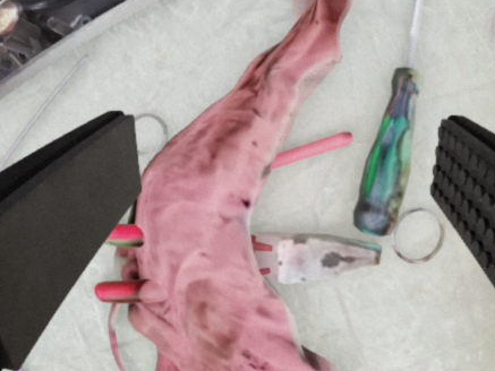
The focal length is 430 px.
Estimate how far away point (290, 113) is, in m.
0.259
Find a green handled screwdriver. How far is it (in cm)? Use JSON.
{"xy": [389, 190], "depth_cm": 27.5}
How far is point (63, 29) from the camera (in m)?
0.230
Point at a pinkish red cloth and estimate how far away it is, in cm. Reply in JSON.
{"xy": [258, 355], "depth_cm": 28.6}
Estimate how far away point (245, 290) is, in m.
0.283
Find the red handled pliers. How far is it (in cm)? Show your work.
Location: (272, 260)
Edge pixels: (314, 280), (316, 234)
Apparent size = √((316 - 314)² + (280 - 234)²) = 46 px
Physical size ≈ 3.3 cm
Distance from the camera = focal length × physical size / apparent size = 430 × 3.3 / 46 = 30.8 cm
